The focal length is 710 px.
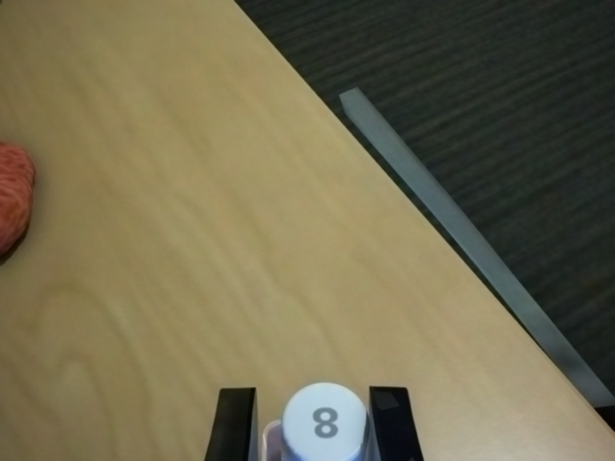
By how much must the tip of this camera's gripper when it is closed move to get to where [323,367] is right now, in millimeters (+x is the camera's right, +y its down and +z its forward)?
(4, 2, 70)

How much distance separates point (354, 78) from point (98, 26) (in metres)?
1.088

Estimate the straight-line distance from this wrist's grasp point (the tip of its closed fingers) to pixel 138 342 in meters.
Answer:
0.091

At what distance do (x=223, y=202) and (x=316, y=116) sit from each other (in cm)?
5.4

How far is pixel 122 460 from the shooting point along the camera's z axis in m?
0.199

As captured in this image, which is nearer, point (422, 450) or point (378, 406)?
point (378, 406)

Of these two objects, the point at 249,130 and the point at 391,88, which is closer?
the point at 249,130

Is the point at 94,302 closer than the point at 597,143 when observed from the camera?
Yes

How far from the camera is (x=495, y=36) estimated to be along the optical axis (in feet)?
4.704

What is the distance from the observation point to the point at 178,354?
0.715ft

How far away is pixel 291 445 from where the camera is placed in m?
0.133

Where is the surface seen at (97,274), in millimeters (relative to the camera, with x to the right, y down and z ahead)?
(-69, 15, 234)

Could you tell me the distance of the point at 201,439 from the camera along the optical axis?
0.203 m

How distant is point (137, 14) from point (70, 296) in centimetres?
14.1

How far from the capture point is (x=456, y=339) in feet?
0.730

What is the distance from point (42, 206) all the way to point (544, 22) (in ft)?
4.618

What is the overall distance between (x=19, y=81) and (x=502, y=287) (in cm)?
92.4

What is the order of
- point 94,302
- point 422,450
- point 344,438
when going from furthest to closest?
point 94,302 → point 422,450 → point 344,438

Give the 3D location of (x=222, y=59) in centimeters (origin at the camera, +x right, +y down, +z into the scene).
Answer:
(-3.5, -7.1, 29.4)

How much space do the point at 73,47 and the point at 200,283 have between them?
0.427 feet

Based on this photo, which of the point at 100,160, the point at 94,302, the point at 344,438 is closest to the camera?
the point at 344,438

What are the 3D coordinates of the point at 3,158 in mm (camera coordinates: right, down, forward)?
(-106, -25, 248)

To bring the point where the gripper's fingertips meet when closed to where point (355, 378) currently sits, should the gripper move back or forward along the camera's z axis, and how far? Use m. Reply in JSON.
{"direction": "forward", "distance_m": 0.068}

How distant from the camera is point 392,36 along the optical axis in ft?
4.688

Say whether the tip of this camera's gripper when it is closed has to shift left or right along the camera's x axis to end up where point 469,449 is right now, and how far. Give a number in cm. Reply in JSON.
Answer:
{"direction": "right", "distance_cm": 4.5}

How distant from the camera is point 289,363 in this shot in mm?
217

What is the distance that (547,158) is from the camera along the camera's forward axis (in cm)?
124.9
